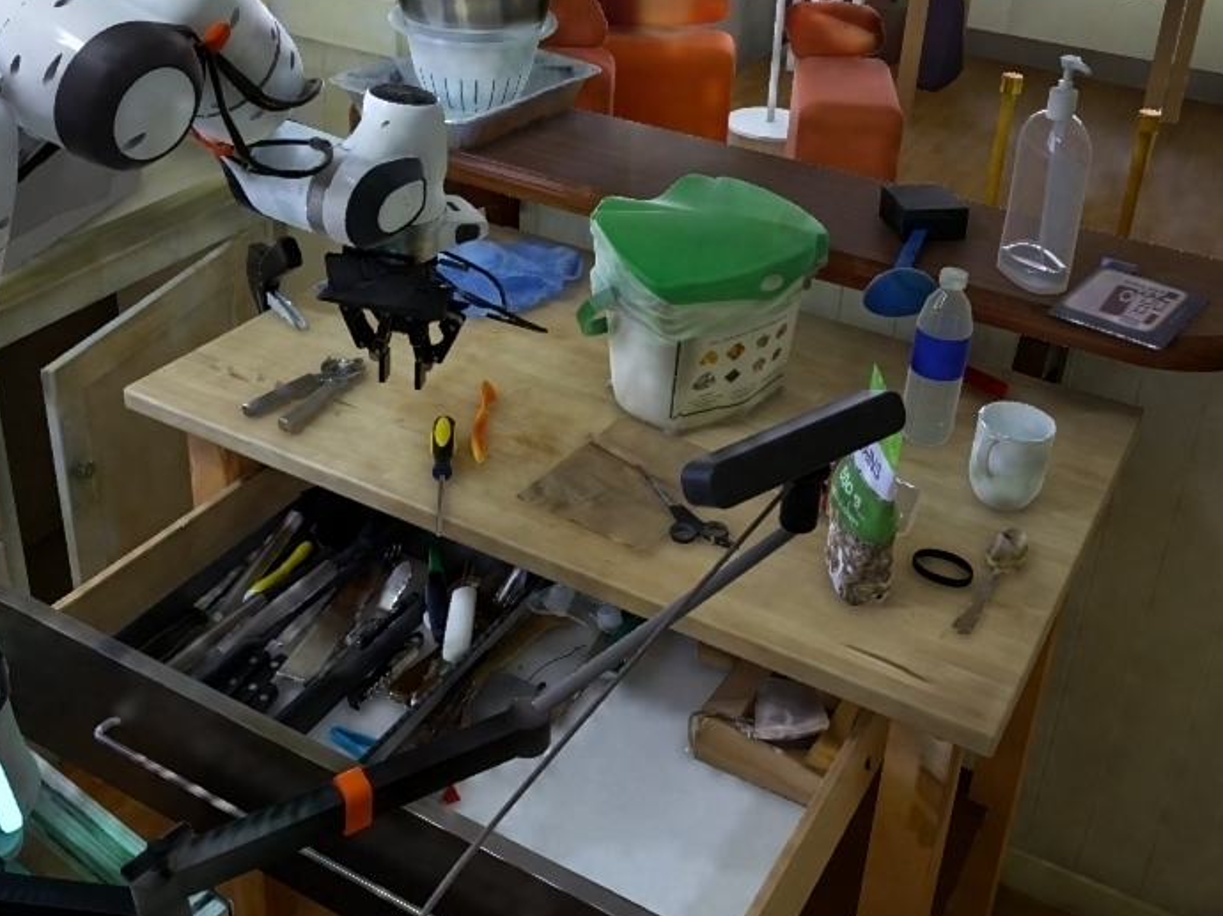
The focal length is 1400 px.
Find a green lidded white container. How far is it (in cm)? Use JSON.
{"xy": [670, 273], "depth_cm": 151.1}
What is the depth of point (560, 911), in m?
1.10
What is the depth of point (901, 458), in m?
1.60
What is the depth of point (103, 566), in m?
2.10
